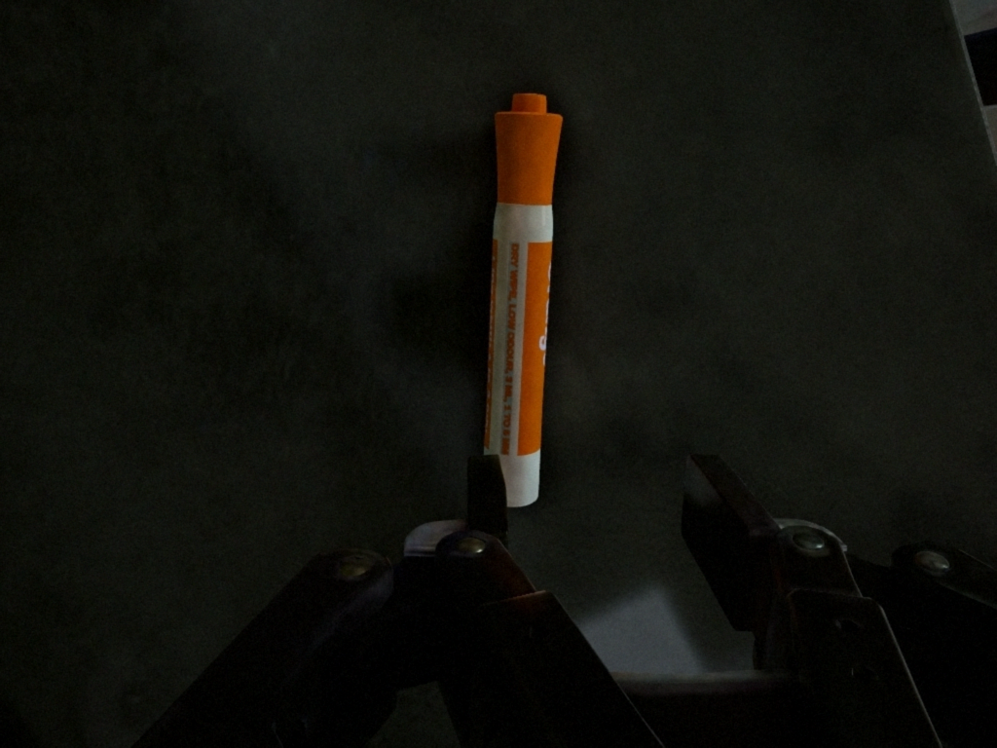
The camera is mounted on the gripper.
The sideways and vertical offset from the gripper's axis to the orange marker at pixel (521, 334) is 12 millimeters left and 25 millimeters up.
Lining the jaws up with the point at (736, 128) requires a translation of 52 millimeters right and 81 millimeters up.
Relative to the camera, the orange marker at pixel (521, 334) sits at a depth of 210 millimeters.
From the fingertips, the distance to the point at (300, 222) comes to 116 millimeters.
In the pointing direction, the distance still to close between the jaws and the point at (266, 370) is 67 millimeters.
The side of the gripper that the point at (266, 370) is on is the left.
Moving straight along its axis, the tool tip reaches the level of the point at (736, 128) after 69 millimeters.
